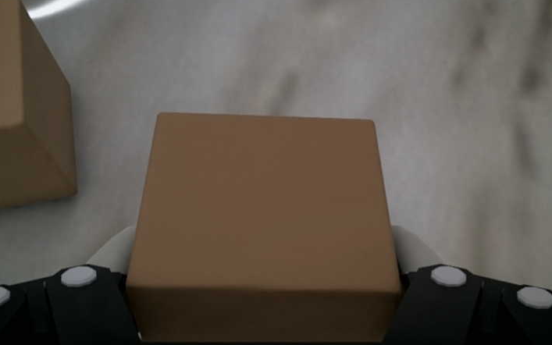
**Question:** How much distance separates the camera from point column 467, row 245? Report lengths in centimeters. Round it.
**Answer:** 22

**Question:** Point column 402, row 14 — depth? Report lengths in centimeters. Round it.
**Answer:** 27

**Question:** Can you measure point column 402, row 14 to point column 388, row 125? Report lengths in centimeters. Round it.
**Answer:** 5

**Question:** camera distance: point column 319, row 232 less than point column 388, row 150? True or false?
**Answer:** True.

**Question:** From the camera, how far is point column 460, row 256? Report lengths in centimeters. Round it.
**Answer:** 22

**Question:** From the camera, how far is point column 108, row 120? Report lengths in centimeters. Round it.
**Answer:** 25

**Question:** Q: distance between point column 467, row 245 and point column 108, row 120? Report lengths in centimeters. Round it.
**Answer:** 14

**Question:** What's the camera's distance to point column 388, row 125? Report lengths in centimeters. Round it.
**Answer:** 25

